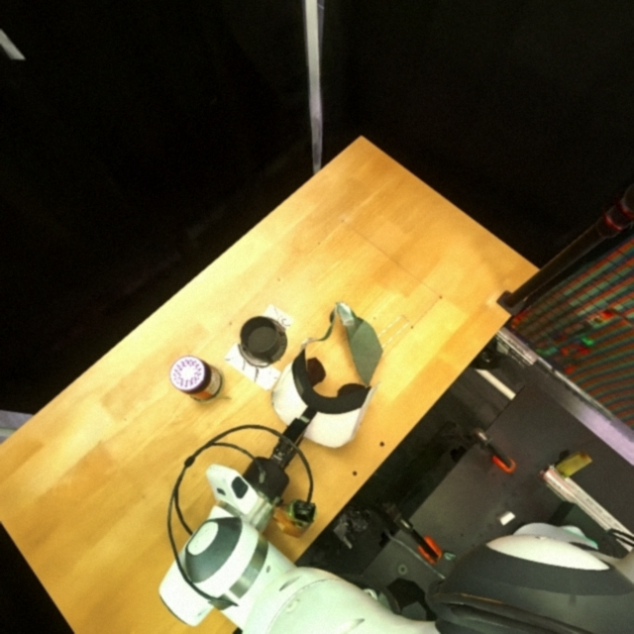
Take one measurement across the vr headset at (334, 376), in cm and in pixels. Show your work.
True size ≈ 16.7 cm
Edges: (299, 353), (370, 400)
Size in the image = sqrt((370 - 299)^2 + (400 - 353)^2) = 85 px
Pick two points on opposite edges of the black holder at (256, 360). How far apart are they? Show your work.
True size ≈ 16.6 cm
Edges: (245, 375), (284, 313)
Size in the image = sqrt((284 - 245)^2 + (375 - 313)^2) = 73 px
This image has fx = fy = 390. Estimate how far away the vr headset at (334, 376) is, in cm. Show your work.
Distance = focal length * true size / size in the image = 390 * 16.7 / 85 = 76.6 cm
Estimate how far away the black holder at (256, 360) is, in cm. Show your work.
Distance = focal length * true size / size in the image = 390 * 16.6 / 73 = 88.7 cm
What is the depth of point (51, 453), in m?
0.814
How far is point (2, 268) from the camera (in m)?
0.834
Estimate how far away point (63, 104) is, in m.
0.763
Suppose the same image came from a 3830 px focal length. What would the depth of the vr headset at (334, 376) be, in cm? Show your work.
Distance = focal length * true size / size in the image = 3830 * 16.7 / 85 = 752.5 cm
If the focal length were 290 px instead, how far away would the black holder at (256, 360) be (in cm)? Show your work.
Distance = focal length * true size / size in the image = 290 * 16.6 / 73 = 65.9 cm
